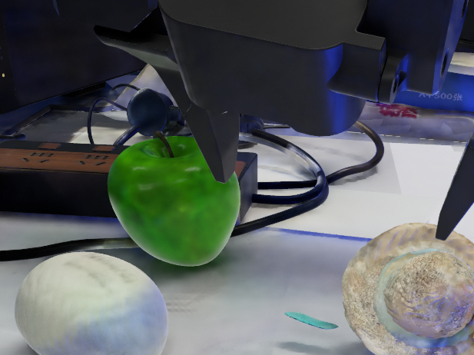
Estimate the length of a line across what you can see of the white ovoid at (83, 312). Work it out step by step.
Physical span ~ 7.1 cm
Edges: (17, 294), (167, 335)
Span in pixels = sqrt((167 - 17)**2 + (335 - 294)**2) = 156 px
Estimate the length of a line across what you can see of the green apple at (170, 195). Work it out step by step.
Physical span ~ 8.2 cm
Edges: (120, 153), (227, 242)
Span in pixels = sqrt((227 - 120)**2 + (242 - 153)**2) = 139 px
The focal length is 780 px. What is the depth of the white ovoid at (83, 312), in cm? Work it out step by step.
Distance = focal length * physical span / span in pixels = 780 * 7.1 / 156 = 35.5 cm
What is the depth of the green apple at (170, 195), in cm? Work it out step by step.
Distance = focal length * physical span / span in pixels = 780 * 8.2 / 139 = 46.0 cm
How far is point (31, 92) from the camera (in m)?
0.734
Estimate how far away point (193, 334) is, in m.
0.404
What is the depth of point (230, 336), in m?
0.403
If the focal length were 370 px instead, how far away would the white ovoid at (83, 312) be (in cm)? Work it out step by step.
Distance = focal length * physical span / span in pixels = 370 * 7.1 / 156 = 16.8 cm
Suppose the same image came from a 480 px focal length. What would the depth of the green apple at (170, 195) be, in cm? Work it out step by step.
Distance = focal length * physical span / span in pixels = 480 * 8.2 / 139 = 28.3 cm
